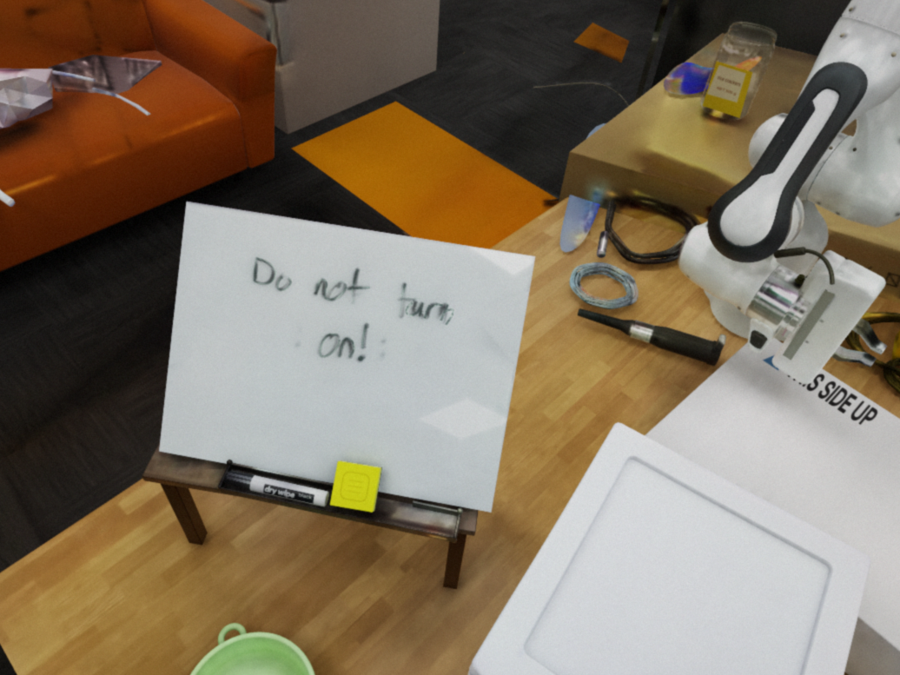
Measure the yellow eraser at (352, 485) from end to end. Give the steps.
True size ~ 5.2 cm
Opposite edges: (333, 482), (378, 490)
Apparent size = sqrt((378 - 333)**2 + (490 - 482)**2) = 46 px
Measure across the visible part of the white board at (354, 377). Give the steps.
True size ~ 40.1 cm
Opposite edges: (170, 348), (510, 402)
Apparent size = sqrt((510 - 170)**2 + (402 - 348)**2) = 344 px
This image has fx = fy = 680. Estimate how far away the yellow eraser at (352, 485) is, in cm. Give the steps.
Depth = focal length * true size / apparent size = 680 * 5.2 / 46 = 76.9 cm
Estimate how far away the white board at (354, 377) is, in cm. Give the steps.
Depth = focal length * true size / apparent size = 680 * 40.1 / 344 = 79.3 cm
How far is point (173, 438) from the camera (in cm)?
80.7
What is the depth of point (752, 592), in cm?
63.3
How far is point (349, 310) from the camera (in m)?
0.772
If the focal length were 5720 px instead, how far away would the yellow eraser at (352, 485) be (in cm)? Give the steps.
Depth = focal length * true size / apparent size = 5720 * 5.2 / 46 = 646.6 cm
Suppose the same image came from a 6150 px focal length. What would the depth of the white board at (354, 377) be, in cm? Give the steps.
Depth = focal length * true size / apparent size = 6150 * 40.1 / 344 = 716.9 cm
